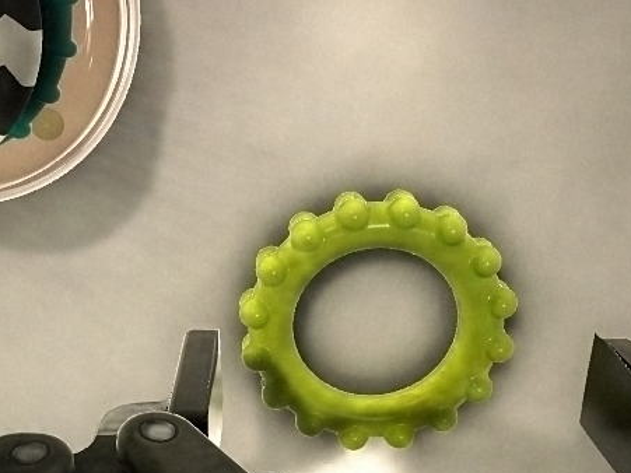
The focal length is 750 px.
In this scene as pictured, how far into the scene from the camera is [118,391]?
19.7 cm

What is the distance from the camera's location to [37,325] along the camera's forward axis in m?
0.19

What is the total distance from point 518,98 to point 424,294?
0.172 feet

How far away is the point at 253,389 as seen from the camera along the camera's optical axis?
20.0cm

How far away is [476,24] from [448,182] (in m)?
0.04

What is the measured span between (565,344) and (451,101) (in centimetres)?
7.2

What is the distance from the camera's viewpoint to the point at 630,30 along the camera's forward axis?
0.587 feet

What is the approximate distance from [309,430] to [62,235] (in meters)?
0.08

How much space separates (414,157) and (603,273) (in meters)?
0.06

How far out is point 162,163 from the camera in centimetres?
17.9

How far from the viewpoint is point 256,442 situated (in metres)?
0.20

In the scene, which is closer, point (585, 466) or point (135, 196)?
point (135, 196)

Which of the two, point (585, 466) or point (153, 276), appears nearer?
point (153, 276)

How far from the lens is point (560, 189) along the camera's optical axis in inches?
7.46

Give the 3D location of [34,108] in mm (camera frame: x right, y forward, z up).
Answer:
(-55, 143, 25)

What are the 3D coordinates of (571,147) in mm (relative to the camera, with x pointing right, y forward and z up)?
(60, 186, 21)

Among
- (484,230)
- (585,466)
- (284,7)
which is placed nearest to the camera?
(284,7)

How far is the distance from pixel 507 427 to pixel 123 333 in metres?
0.11

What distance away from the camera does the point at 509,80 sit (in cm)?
18.0

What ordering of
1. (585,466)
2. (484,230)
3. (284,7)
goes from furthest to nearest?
1. (585,466)
2. (484,230)
3. (284,7)

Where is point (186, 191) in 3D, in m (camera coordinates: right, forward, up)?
(-0.031, 0.182, 0.011)

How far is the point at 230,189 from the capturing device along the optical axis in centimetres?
18.3
